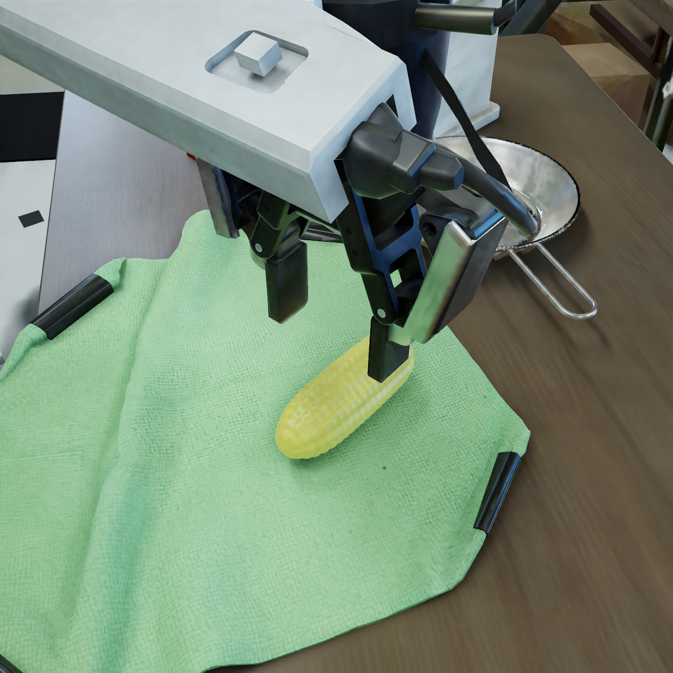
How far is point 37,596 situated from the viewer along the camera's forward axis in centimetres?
34.3

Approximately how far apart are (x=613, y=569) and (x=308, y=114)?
26.4 centimetres

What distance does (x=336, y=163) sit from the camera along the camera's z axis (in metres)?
0.19

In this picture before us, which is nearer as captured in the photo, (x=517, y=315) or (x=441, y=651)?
(x=441, y=651)

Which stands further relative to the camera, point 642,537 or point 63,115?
point 63,115

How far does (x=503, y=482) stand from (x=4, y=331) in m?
1.31

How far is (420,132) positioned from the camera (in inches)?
10.88

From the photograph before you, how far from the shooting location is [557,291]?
0.49 m

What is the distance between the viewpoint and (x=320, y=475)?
0.39 meters

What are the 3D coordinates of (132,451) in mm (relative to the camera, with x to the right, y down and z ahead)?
(-98, 55, 386)

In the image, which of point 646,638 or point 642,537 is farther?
point 642,537

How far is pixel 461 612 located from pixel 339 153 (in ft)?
0.75

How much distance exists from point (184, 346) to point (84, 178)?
0.21 m

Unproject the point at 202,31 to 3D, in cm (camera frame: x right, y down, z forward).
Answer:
(-3.3, -7.5, 19.8)

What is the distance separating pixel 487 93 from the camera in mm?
630

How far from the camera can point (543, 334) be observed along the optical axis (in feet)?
1.52

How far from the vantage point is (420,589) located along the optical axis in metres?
0.34
